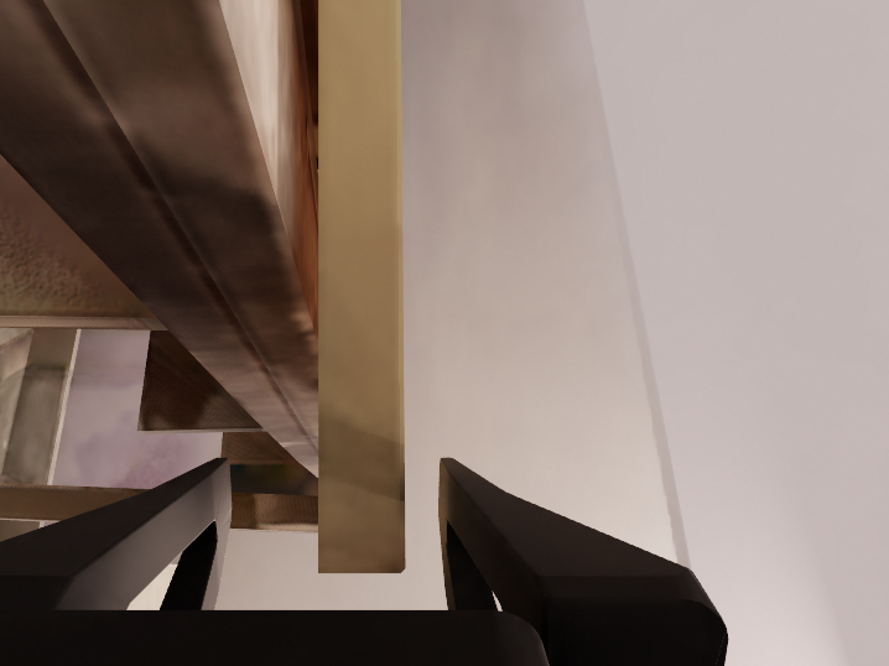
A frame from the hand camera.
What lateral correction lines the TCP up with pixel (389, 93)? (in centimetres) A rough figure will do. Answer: 1 centimetre right
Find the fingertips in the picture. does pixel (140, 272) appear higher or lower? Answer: Higher
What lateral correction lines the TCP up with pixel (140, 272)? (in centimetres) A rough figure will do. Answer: 5 centimetres left
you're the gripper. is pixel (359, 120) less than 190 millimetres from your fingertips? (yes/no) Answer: Yes
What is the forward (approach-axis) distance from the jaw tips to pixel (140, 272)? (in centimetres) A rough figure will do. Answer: Roughly 2 centimetres
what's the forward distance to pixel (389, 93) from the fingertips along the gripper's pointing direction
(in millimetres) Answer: Roughly 16 millimetres
